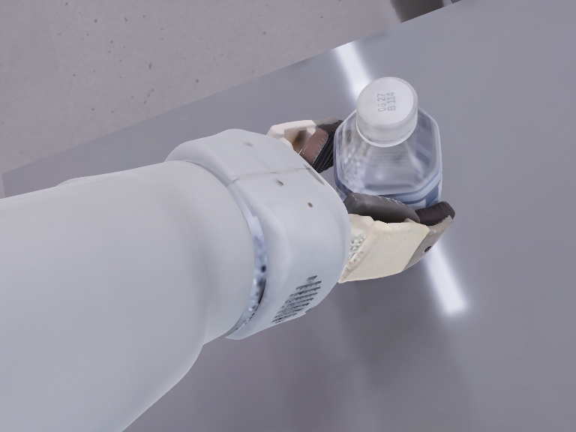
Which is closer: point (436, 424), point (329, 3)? Point (436, 424)
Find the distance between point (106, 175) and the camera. 0.22 meters
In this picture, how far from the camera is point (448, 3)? 1.58 meters
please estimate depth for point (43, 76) 1.70 meters
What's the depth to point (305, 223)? 0.26 meters
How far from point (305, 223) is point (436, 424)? 0.24 meters
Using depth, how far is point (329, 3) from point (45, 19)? 0.80 meters
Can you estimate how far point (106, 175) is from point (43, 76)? 1.63 meters
